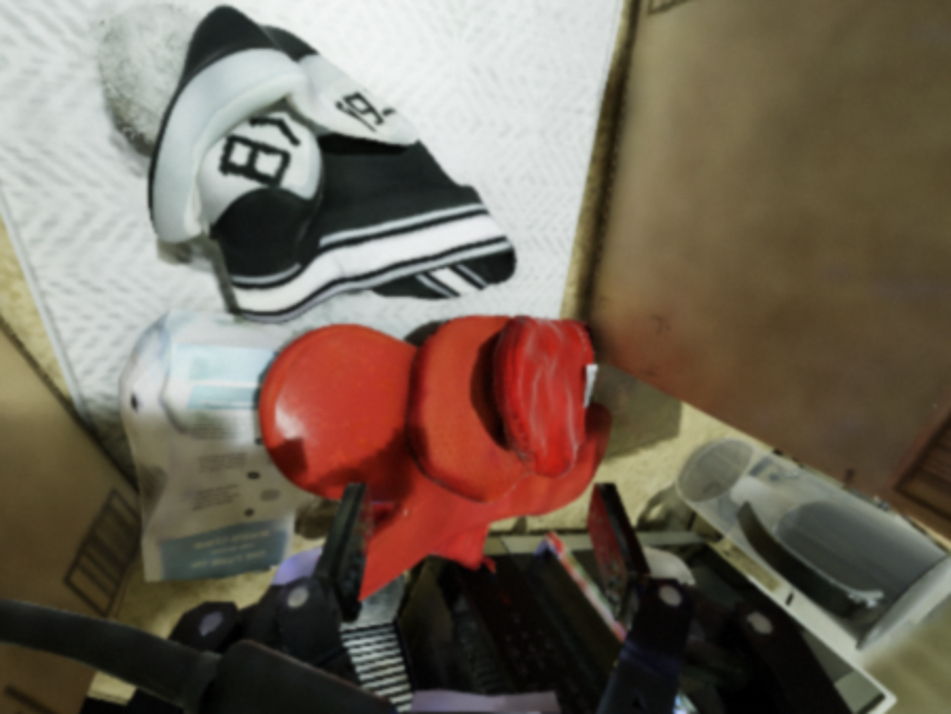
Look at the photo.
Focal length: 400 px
what is distance of the red oven mitt at (526,403) to the camera
Measure in millimetres. approximately 260 mm
will need to grip the clear water pitcher at (839,568), how wide is it
Measure in millimetres. approximately 141 mm
